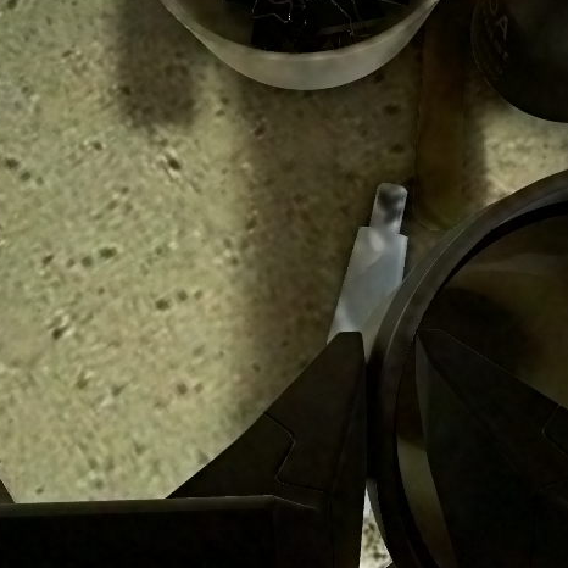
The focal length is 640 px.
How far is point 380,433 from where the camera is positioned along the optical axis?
84 mm

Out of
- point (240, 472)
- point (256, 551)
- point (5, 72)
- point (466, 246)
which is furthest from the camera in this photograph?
point (5, 72)

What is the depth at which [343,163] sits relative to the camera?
0.341m

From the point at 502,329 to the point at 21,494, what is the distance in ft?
0.807

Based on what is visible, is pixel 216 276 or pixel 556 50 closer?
pixel 556 50

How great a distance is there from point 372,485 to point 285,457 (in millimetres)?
35

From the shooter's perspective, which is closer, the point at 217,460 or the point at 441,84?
the point at 217,460

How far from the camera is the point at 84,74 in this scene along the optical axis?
363 millimetres

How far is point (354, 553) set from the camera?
8.2 centimetres

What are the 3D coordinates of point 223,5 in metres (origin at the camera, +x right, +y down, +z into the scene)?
(-0.033, -0.155, 0.347)

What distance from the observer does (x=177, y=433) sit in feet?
1.081

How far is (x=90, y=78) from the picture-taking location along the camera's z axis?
1.189 ft

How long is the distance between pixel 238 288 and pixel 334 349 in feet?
0.788

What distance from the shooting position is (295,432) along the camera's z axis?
0.237 feet

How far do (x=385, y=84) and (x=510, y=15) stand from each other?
0.083 m

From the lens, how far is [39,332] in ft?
1.128

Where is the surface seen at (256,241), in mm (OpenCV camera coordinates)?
(-14, -23, 339)

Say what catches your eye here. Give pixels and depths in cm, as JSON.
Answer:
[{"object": "binder clip", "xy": [352, 17], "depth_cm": 32.0}]
